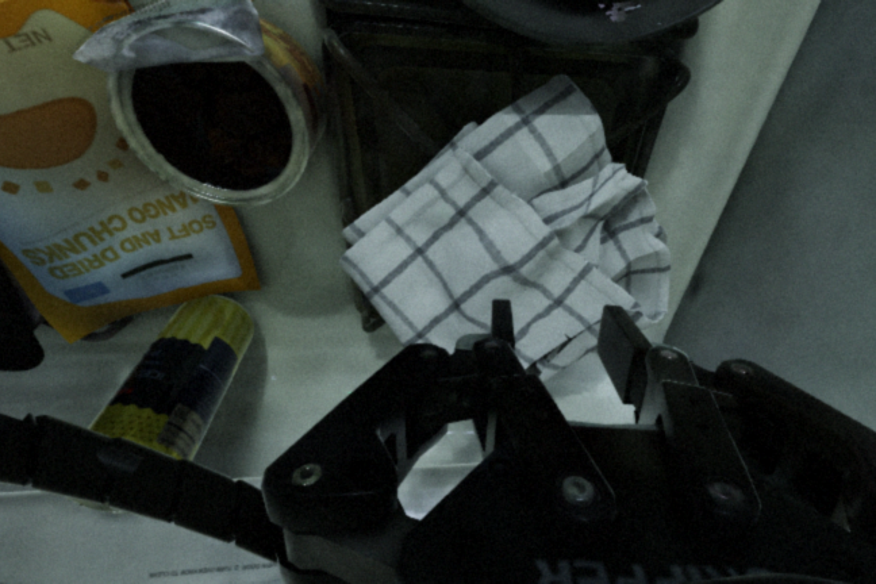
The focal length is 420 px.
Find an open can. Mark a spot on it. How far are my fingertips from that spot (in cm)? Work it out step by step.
Where the fingertips would meet: at (553, 324), depth ≈ 17.1 cm
Open can: at (295, 80), depth ≈ 20.4 cm
Forward = object depth - fingertip depth = 20.4 - 17.1 = 3.3 cm
Right of the fingertips ≈ -12.1 cm
Down from the fingertips ≈ -11.7 cm
Distance = √(forward² + right² + down²) = √(3.3² + (-12.1)² + (-11.7)²) = 17.2 cm
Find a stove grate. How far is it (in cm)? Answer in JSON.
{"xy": [345, 57], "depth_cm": 21.3}
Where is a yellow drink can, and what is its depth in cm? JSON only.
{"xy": [200, 358], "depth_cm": 28.1}
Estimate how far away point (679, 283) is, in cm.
36.4
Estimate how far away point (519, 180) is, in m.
0.225
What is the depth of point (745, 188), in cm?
34.5
